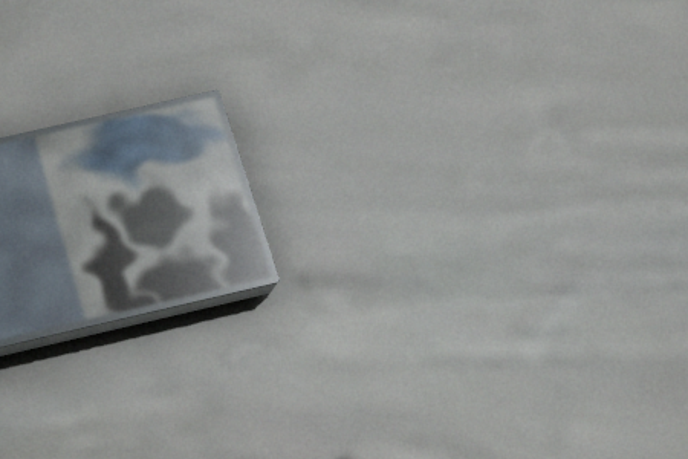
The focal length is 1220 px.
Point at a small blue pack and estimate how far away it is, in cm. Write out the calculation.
Pixel: (80, 266)
Edges: (43, 128), (91, 335)
Size in the image = sqrt((91 - 43)**2 + (335 - 128)**2) = 212 px
Real size ~ 4.9 cm
Distance from the camera = focal length * real size / size in the image = 1220 * 4.9 / 212 = 28.2 cm
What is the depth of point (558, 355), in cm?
30.6
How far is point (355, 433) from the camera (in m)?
0.293
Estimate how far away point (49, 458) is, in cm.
28.0
